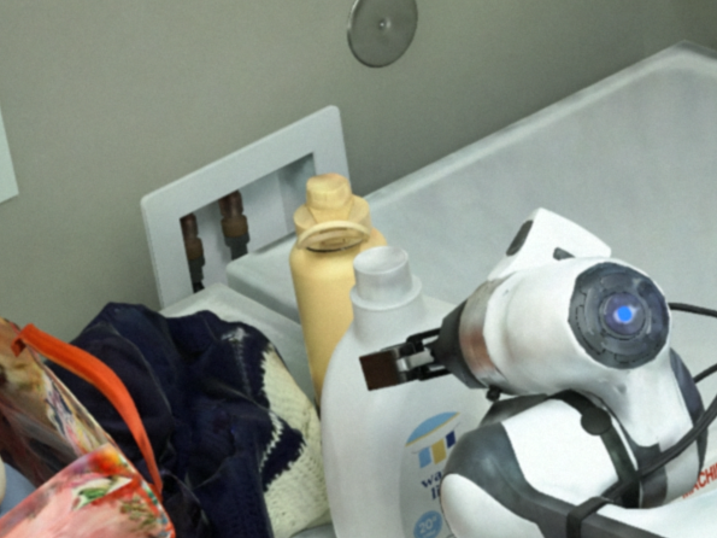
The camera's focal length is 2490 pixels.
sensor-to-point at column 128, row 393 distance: 7 ft
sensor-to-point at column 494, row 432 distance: 5 ft
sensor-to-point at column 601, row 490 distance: 5 ft
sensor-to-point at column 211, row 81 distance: 9 ft
